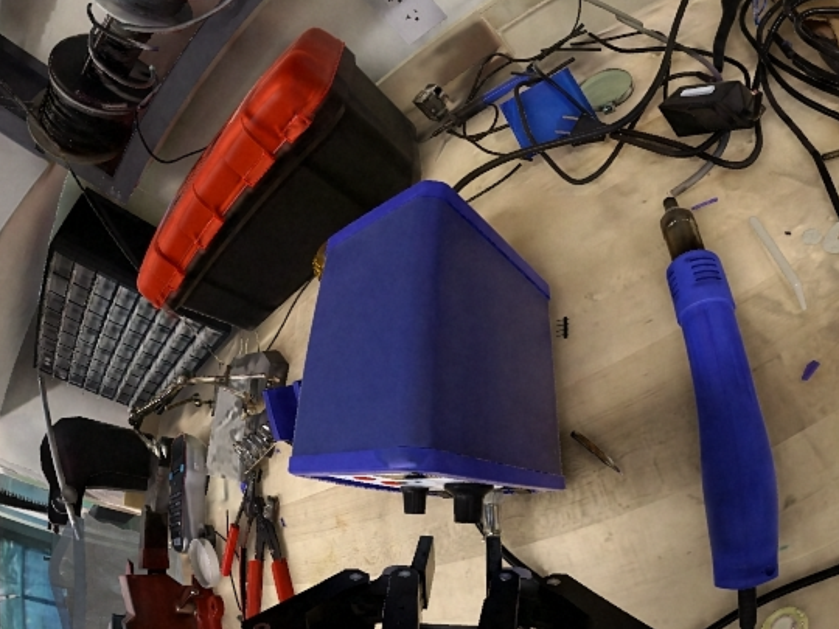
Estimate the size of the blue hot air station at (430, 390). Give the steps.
Real size ≈ 16.1 cm
Edges: (395, 492), (489, 225)
Size in the image = √((489 − 395)² + (492 − 225)²) = 283 px
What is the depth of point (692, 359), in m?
0.201
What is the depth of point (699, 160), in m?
0.275
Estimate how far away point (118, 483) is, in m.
0.542
